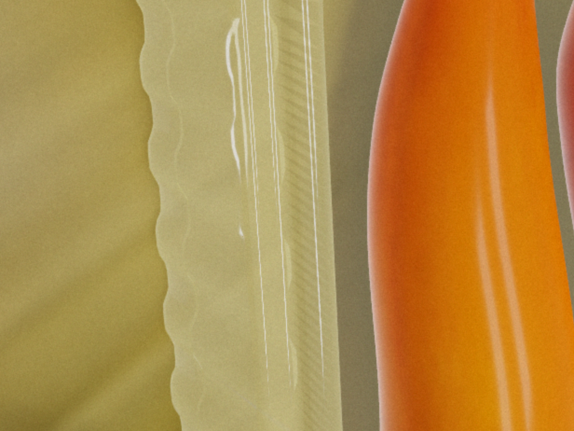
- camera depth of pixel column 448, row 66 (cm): 14
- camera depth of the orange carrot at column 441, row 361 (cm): 14
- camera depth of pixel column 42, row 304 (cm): 14
